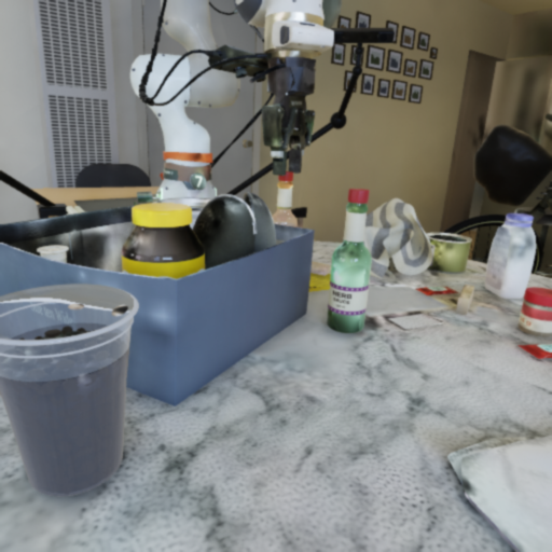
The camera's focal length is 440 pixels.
Q1. Which is nearer to the camera, would you say: the green bottle @ column 342, row 283 or the point at column 170, row 508?
A1. point at column 170, row 508

Q2. The white bottle @ column 514, row 278 is how far from the green bottle @ column 342, row 283? I need it in cm.
A2. 33.4

Q3. Distance of the point at column 421, row 415 relative to the cup @ column 57, row 444? I need it in cm.
A3. 28.9

Q4. how far away is the white bottle @ column 514, row 278 from the camera in this shot
I need it in cm.
A4. 68.2

Q5. Distance, the point at column 170, row 508 to the point at column 146, row 451? I need it in cm.
A5. 6.0

Q6. dist the point at column 518, row 160 to the point at column 120, row 259? I need it in cm.
A6. 190.0

Q7. For this image, determine the depth of the cup @ column 57, row 444. I need it in cm.
A7. 26.3

Q8. In this photo, does the point at column 518, row 160 lie less than 130 cm from the point the shot was taken from? Return a boolean.
A8. false

